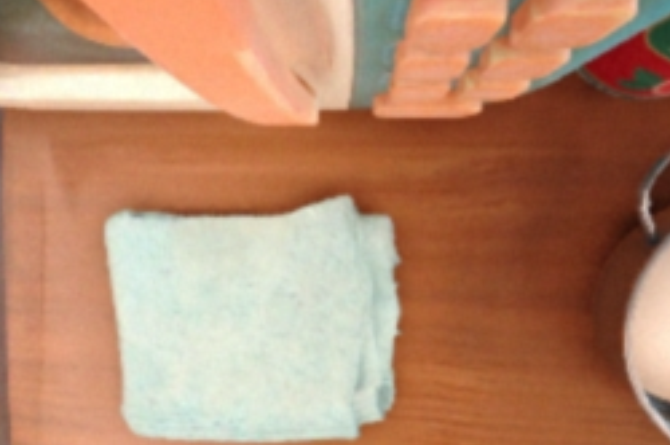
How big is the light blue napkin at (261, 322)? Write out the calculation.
Actual size: about 12.1 cm
Edges: (118, 331), (399, 314)
Apparent size = sqrt((399 - 118)^2 + (331 - 314)^2) = 282 px
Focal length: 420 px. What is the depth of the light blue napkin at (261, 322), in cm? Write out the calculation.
Depth = focal length * actual size / apparent size = 420 * 12.1 / 282 = 18.0 cm
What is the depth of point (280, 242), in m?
0.171
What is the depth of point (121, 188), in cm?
18.6
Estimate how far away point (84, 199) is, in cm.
18.8
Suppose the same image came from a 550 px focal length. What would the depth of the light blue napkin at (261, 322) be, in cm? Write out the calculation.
Depth = focal length * actual size / apparent size = 550 * 12.1 / 282 = 23.6 cm
